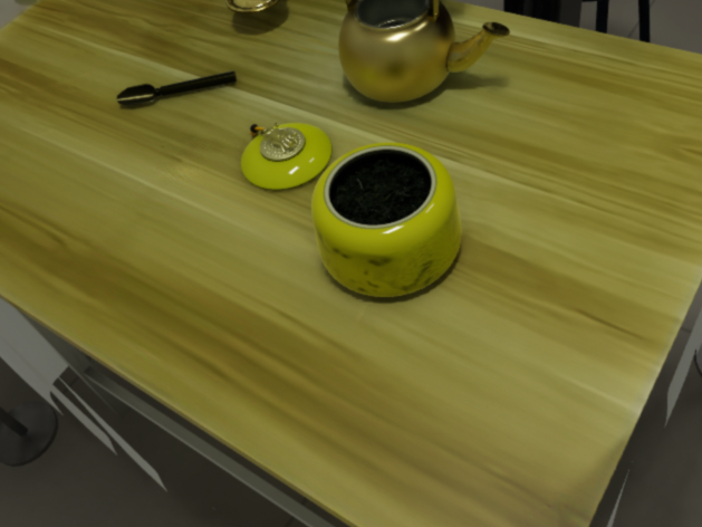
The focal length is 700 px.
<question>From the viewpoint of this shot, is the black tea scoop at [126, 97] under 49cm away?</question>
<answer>No</answer>
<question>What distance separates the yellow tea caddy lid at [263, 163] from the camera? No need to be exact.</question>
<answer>Approx. 73cm</answer>
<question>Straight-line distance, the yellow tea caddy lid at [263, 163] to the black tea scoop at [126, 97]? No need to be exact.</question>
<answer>Approx. 24cm</answer>
